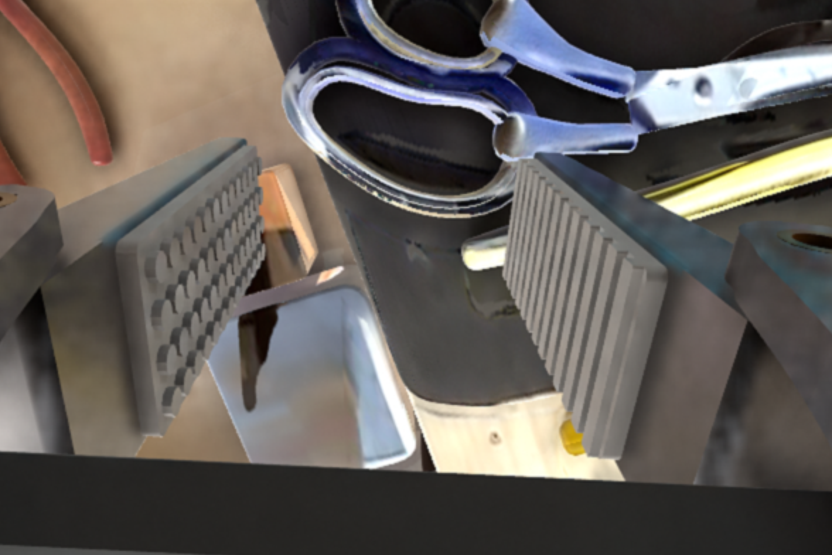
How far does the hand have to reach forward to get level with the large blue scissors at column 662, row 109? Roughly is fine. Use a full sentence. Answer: The forward distance from the fingertips along the gripper's pointing direction to the large blue scissors at column 662, row 109 is 7 cm.
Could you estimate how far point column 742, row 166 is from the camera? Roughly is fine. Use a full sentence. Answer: The camera sees point column 742, row 166 at a depth of 16 cm.
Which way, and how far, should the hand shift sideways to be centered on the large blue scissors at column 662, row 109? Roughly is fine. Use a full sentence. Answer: The left/right displacement of the large blue scissors at column 662, row 109 relative to the tool tip is 8 cm right.
